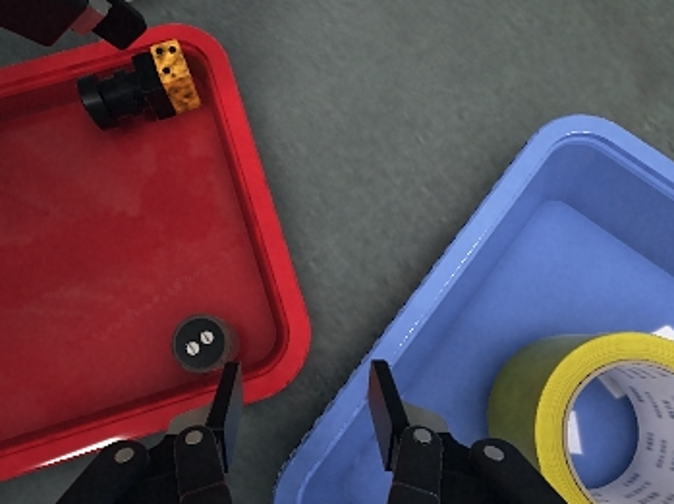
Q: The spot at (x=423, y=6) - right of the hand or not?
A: Yes
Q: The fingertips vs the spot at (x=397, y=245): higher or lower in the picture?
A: The fingertips are lower in the picture.
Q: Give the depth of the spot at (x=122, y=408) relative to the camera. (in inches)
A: About 9.2 in from the camera.
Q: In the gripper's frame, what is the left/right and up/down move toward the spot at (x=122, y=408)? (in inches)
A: About 4.4 in left and 2.6 in down.
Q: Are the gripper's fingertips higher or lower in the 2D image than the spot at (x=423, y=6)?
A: The gripper's fingertips are lower in the 2D image.
